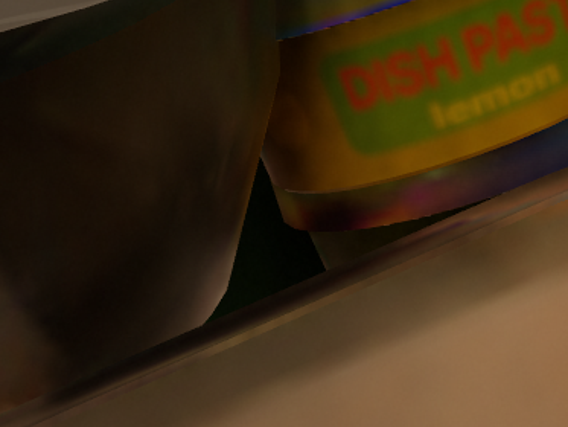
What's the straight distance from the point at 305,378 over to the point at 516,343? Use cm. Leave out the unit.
4.5
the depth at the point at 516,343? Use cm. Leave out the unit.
62.0
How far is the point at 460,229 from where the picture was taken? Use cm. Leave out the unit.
61.7
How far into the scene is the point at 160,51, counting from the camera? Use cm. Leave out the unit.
57.1
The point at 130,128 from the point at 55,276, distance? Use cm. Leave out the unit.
3.3
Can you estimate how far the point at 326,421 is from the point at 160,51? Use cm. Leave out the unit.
8.5
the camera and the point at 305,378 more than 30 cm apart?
Yes
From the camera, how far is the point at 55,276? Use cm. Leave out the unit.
58.5
